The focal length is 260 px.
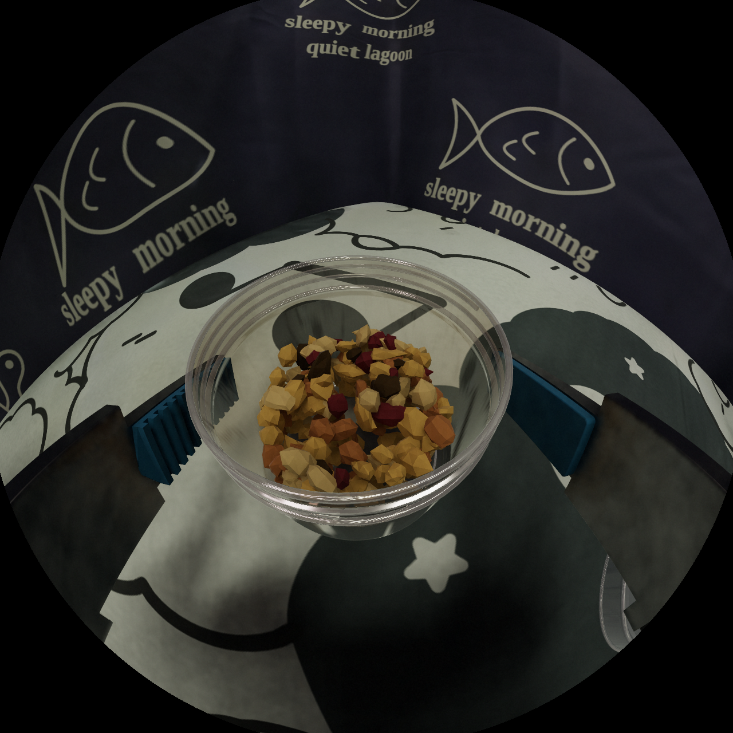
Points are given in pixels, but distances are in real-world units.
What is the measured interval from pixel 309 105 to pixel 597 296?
446mm

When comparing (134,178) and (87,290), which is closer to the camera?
(134,178)

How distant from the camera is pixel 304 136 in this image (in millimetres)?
268

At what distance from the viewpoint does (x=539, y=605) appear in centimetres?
5.5

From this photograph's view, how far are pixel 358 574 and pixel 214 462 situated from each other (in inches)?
3.05

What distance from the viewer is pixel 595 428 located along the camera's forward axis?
0.129ft

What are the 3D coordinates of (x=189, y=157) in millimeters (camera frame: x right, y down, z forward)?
(-193, -229, 176)

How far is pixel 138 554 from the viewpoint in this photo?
0.064 meters

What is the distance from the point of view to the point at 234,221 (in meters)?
0.289

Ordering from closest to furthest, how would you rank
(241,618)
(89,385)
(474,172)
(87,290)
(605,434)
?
(605,434) < (241,618) < (89,385) < (87,290) < (474,172)

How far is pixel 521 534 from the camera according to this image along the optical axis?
7.7 cm

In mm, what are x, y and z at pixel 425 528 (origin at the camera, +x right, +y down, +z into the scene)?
(22, 60, 84)

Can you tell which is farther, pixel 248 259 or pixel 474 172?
pixel 474 172

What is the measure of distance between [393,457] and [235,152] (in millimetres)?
373

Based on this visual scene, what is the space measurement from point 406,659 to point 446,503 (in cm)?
6.5

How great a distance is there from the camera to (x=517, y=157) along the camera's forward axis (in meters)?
0.209

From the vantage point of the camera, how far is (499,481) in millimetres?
94
